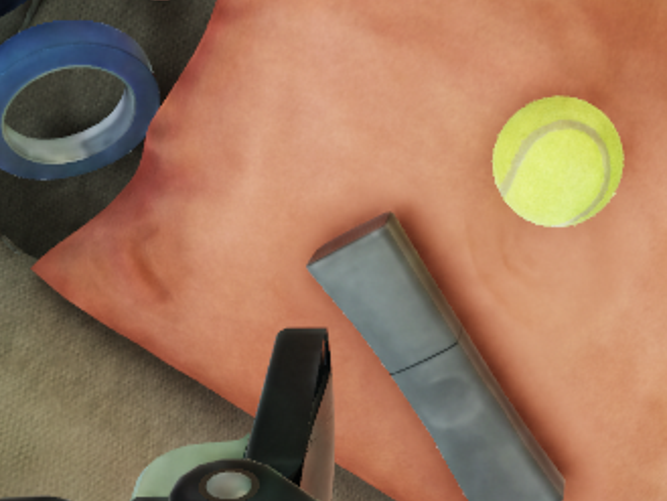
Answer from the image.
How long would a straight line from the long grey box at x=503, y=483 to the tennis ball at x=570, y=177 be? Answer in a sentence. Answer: distance from the long grey box at x=503, y=483 to the tennis ball at x=570, y=177 is roughly 18.6 centimetres
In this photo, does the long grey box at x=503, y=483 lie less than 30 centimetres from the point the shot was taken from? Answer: no
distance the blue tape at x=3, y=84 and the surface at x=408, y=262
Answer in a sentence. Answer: Measured point to point, the blue tape at x=3, y=84 and the surface at x=408, y=262 are 25.1 centimetres apart.
